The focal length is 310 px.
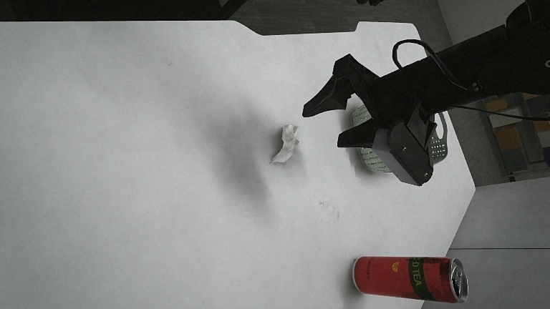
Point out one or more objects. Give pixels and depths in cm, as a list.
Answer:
- red drink can (446, 280): 38.3 cm

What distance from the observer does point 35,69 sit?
0.857 ft

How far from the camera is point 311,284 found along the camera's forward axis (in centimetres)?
42.0

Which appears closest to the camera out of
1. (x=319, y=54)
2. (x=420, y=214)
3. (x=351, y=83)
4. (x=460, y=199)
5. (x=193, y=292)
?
(x=193, y=292)

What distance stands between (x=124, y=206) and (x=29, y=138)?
0.09 metres

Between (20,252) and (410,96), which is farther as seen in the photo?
(410,96)

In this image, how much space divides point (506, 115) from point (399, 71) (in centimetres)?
9.9

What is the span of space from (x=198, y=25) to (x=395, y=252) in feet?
1.71

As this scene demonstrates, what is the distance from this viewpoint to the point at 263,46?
1.539 feet

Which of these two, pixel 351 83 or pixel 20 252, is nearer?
pixel 20 252

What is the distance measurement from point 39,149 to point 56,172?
23 mm

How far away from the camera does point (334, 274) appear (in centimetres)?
45.7

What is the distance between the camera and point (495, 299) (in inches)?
21.88

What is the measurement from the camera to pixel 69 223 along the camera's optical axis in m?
0.25

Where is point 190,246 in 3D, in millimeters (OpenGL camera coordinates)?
(-87, -95, -317)

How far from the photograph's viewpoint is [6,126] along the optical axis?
0.786ft

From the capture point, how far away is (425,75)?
28.6 cm

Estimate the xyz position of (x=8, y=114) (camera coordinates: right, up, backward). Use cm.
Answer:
(-21.0, 3.2, -24.2)
